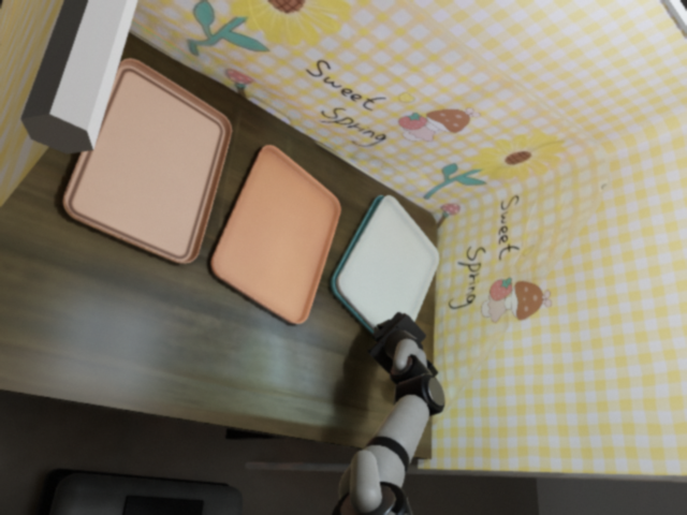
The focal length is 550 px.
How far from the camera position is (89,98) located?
12.6cm

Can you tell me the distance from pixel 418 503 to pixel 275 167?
64.51 inches

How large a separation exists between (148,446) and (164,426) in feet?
0.22

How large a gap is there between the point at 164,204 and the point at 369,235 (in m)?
0.46

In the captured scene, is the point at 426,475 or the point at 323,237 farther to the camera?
the point at 426,475

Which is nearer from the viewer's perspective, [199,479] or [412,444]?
[412,444]

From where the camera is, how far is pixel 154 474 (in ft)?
4.90

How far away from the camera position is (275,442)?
5.849ft

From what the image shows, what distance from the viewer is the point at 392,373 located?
3.020 feet

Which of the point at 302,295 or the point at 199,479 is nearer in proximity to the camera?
the point at 302,295

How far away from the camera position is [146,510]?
1269 mm

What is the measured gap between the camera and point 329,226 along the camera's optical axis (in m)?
1.13

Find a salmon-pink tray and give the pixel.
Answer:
(161, 184)

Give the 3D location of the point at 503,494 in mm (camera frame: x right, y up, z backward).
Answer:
(751, -1108, -2563)

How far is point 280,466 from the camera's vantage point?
5.127ft

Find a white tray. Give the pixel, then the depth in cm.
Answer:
(392, 249), 123.0 cm

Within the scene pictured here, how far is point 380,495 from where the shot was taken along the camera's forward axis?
23.76 inches

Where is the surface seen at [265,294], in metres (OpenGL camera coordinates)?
(-0.139, -0.066, -0.979)

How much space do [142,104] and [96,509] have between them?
0.89m
